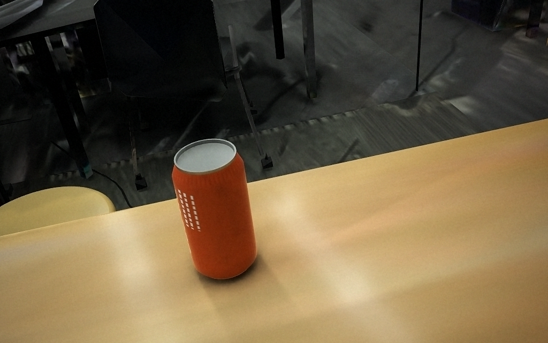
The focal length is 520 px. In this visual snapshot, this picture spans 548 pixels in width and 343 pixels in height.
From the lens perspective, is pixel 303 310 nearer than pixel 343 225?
Yes

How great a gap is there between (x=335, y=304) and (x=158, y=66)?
1.799 metres

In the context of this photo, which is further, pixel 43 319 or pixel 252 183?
pixel 252 183

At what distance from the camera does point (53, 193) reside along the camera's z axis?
123.0cm

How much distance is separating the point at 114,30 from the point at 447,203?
1.736m

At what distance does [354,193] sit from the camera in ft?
1.959

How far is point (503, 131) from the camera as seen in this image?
678 millimetres

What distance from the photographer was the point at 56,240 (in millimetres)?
577

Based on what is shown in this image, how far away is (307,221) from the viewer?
0.564 meters

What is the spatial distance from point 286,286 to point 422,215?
173 mm

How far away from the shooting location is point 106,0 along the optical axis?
193.0cm

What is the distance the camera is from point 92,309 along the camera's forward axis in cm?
48.6

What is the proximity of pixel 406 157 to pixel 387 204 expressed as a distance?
0.102 m

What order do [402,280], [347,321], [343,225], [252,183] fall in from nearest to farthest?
1. [347,321]
2. [402,280]
3. [343,225]
4. [252,183]

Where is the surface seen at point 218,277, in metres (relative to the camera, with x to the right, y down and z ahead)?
(-0.053, 0.101, 0.492)

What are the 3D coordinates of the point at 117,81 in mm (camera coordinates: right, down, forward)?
(-636, -367, 2098)

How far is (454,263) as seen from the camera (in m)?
0.490

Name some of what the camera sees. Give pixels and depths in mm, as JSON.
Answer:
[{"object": "red soda can", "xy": [229, 239], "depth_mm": 470}]
